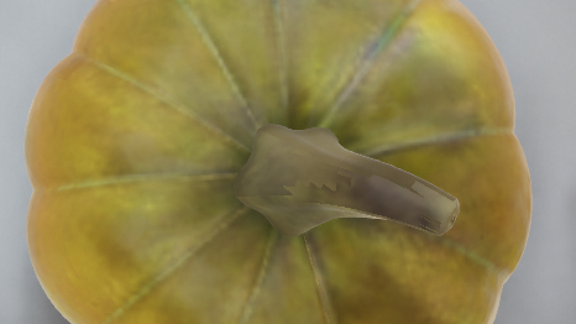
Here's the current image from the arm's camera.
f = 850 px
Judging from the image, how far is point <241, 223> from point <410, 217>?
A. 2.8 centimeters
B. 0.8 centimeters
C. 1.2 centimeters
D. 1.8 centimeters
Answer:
A
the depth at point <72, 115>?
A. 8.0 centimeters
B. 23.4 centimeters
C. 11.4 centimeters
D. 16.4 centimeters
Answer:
C
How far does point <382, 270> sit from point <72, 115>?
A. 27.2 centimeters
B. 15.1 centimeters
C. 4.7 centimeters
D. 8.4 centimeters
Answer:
C
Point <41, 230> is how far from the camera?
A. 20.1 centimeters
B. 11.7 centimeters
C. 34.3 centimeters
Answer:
B
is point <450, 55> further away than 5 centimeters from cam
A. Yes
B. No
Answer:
A
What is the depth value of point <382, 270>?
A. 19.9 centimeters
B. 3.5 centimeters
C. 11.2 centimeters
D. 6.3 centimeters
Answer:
C
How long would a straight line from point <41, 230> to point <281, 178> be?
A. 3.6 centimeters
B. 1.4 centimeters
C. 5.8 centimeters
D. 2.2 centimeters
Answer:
A
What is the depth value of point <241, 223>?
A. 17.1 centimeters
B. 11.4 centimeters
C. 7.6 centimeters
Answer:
B
